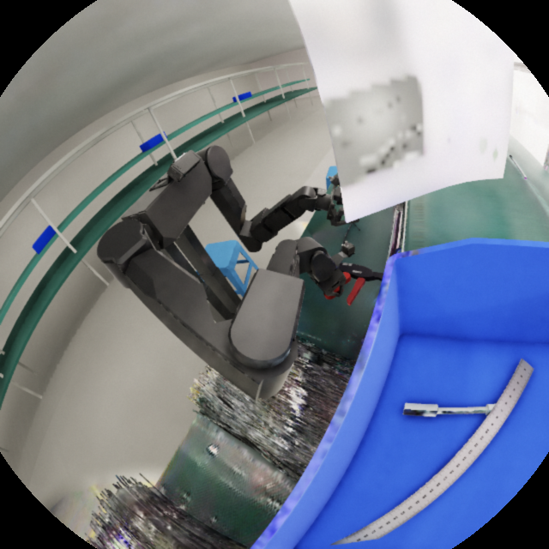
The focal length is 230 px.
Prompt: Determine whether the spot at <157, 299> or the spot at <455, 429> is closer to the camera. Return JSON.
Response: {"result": "spot at <455, 429>"}

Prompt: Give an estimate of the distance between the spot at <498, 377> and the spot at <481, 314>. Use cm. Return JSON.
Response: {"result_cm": 9.4}

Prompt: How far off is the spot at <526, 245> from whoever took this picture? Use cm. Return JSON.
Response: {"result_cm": 10.5}

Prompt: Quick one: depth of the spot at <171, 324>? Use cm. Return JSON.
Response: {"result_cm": 31.6}

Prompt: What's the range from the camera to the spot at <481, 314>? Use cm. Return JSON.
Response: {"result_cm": 18.1}

